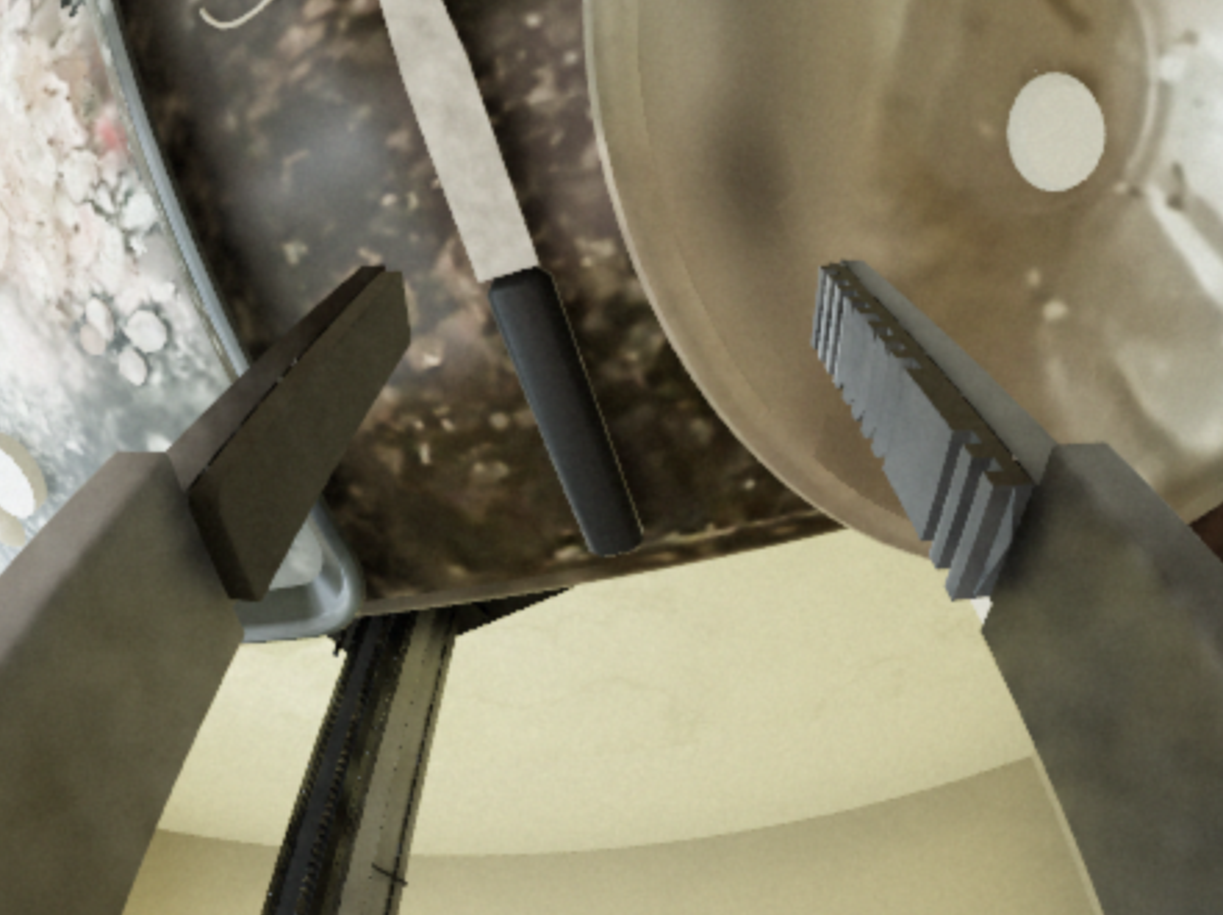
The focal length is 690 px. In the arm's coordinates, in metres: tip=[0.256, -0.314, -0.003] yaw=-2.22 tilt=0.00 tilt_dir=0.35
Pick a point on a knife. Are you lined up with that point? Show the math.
Knife: pixel (453, 103)
Spot straight below the gripper: (614, 177)
Error right in the image ~ -0.041 m
Error up in the image ~ 0.023 m
Image right, in the arm's axes = (cos(yaw), sin(yaw)) = (cos(-2.22), sin(-2.22)) = (-0.605, -0.797)
Image up, in the arm's axes = (-sin(yaw), cos(yaw)) = (0.797, -0.605)
Move = error right * image right + error up * image up = -0.041 * (-0.605, -0.797) + 0.023 * (0.797, -0.605) = (0.043, 0.019) m
Goal = tip + move = (0.256, -0.314) + (0.043, 0.019) = (0.299, -0.295) m
Length of the move = sqrt(0.043**2 + 0.019**2) = 0.047 m
Lined up (within 0.02 m)? 0.047 >= 0.02, so no
